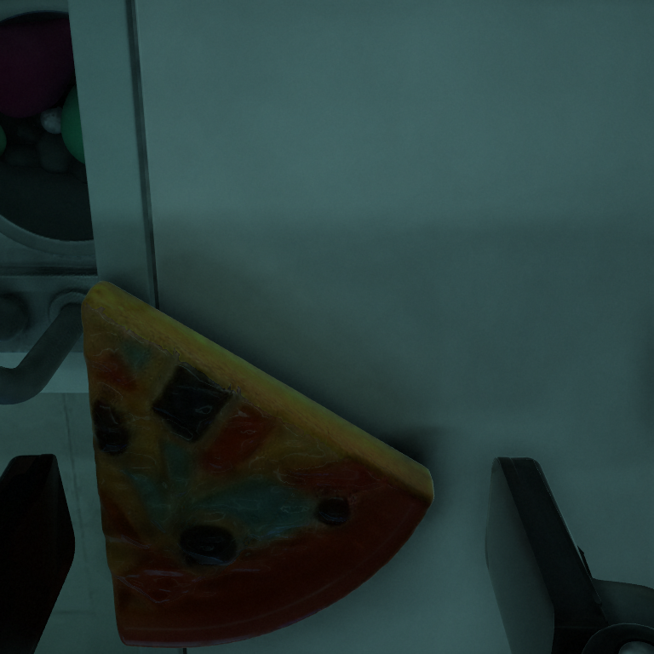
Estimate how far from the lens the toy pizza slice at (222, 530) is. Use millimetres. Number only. 128
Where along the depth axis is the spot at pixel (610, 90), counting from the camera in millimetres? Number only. 119
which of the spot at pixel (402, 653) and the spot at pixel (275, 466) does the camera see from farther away spot at pixel (402, 653)
